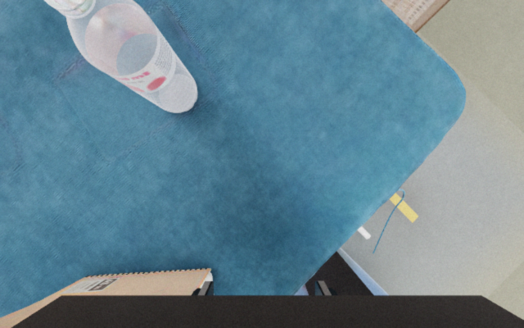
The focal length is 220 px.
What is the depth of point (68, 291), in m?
0.302
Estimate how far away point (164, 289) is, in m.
0.289
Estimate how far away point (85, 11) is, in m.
0.150
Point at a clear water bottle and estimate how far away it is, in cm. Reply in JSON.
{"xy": [108, 31], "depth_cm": 16.8}
